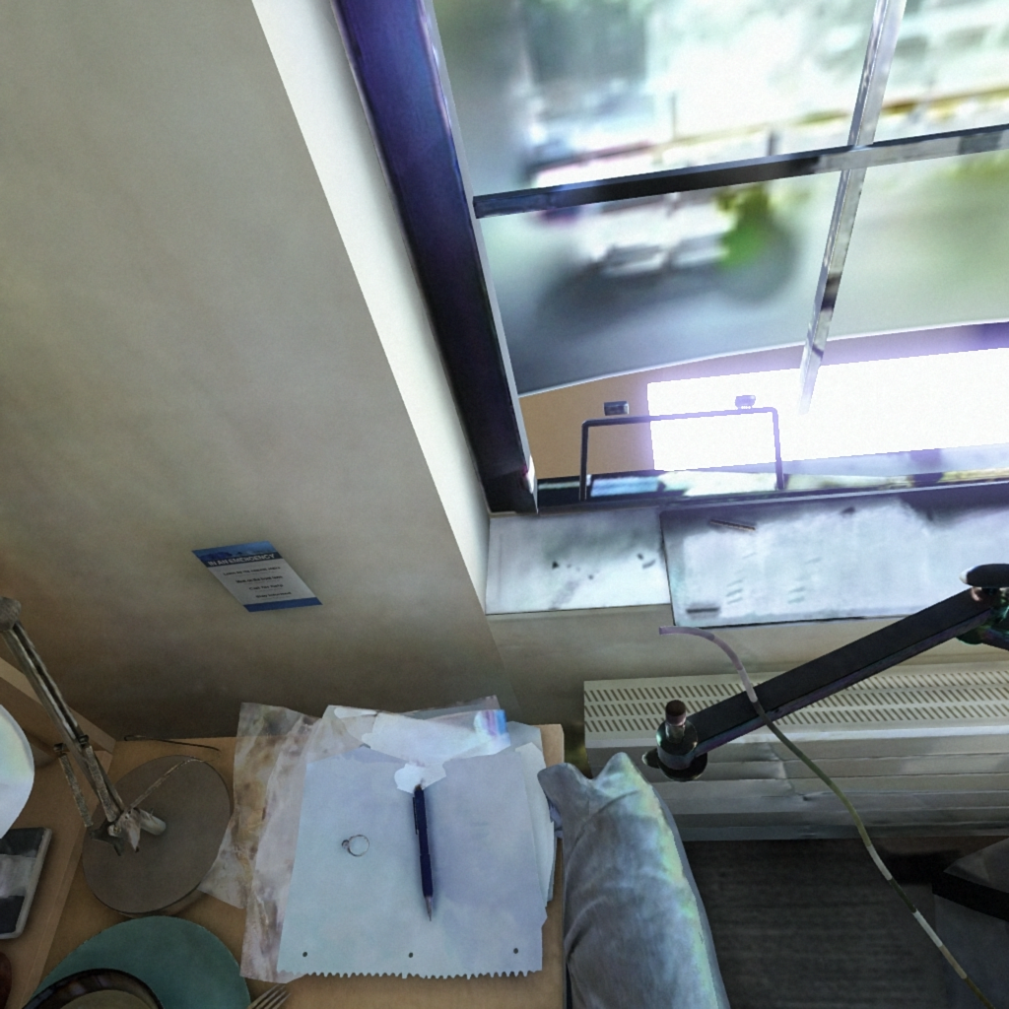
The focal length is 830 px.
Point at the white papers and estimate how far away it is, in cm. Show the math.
Position in the image: (508, 900)
Endpoints: (296, 847), (555, 851)
Size in the image = √((555 − 296)² + (851 − 847)²) = 259 px
Physical size ≈ 27.7 cm
Distance = focal length × physical size ÷ size in the image = 830 × 27.7 ÷ 259 = 88.8 cm
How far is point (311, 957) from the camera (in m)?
0.832
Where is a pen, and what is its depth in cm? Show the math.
Position in the image: (424, 840)
Endpoints: (417, 785), (430, 921)
Size in the image = √((430 − 417)² + (921 − 785)²) = 137 px
Physical size ≈ 13.9 cm
Distance = focal length × physical size ÷ size in the image = 830 × 13.9 ÷ 137 = 84.2 cm
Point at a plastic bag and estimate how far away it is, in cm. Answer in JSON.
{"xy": [266, 824], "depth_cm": 92.8}
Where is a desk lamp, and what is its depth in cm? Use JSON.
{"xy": [143, 831], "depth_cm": 94.7}
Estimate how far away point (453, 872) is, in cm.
86.9
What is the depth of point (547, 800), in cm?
85.9
